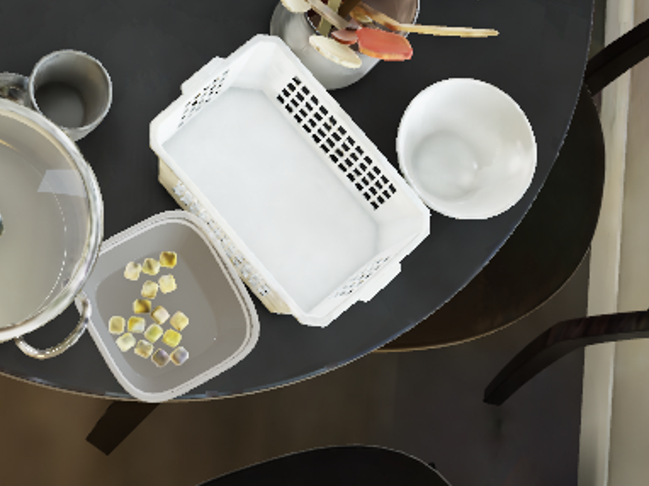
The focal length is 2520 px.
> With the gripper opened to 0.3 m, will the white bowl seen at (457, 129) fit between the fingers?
yes
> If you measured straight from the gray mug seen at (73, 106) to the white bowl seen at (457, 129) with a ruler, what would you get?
I'd say 0.43 m.
